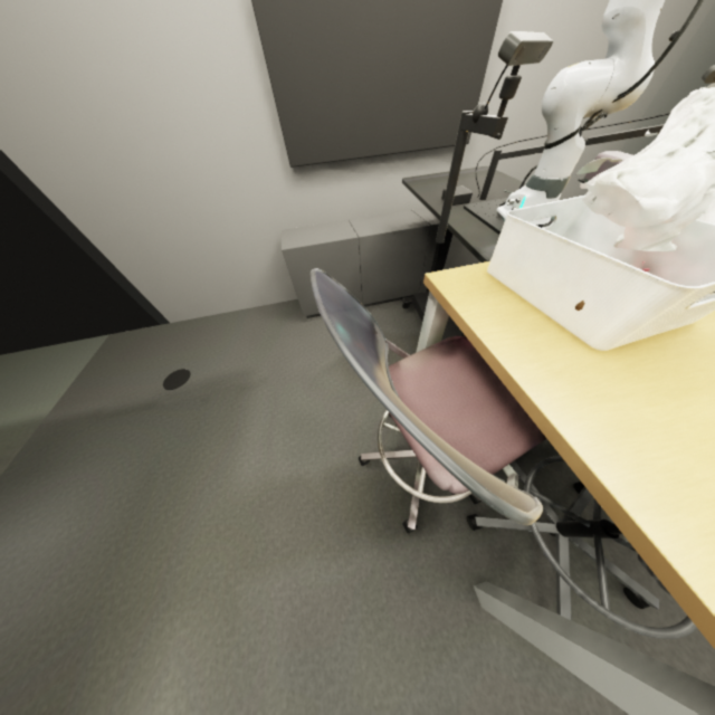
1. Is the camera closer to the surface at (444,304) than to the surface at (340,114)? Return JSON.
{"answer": true}
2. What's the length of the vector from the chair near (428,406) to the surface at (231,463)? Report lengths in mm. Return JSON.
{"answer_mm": 1293}
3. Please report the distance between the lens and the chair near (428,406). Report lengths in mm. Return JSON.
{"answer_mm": 649}
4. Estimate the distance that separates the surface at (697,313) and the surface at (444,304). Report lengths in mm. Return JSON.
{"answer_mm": 467}
